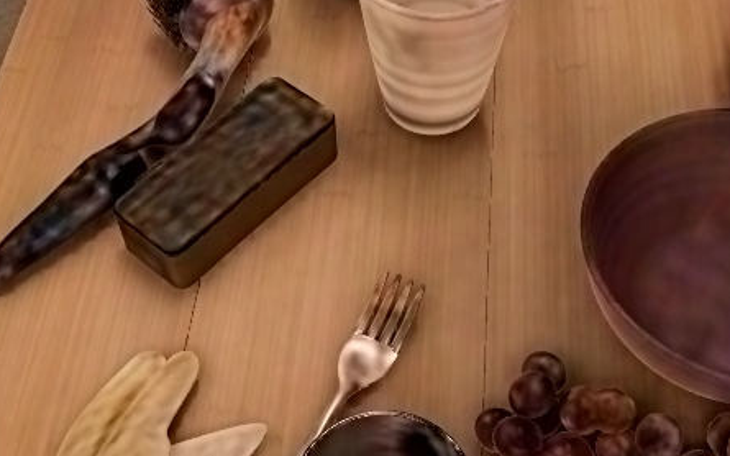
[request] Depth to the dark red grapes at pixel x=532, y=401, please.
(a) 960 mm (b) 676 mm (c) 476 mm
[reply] c
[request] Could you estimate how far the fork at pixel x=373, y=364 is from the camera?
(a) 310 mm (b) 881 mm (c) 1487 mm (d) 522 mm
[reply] d
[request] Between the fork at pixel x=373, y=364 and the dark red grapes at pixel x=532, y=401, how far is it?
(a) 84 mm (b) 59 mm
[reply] a
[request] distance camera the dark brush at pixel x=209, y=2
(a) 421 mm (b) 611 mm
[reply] b
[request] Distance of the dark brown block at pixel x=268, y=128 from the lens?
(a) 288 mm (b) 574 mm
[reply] b
